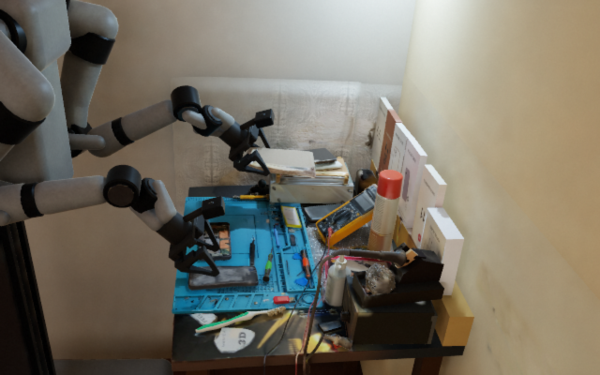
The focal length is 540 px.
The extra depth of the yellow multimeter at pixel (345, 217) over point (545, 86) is 52.3 centimetres.
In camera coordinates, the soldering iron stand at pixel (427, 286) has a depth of 99.4 centimetres.
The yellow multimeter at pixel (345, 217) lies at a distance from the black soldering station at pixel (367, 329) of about 37.0 centimetres.
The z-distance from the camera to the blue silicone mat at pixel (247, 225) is 134.3 centimetres.
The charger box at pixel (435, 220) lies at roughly 102.8 centimetres from the camera.
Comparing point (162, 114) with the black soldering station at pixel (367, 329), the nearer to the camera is the black soldering station at pixel (367, 329).
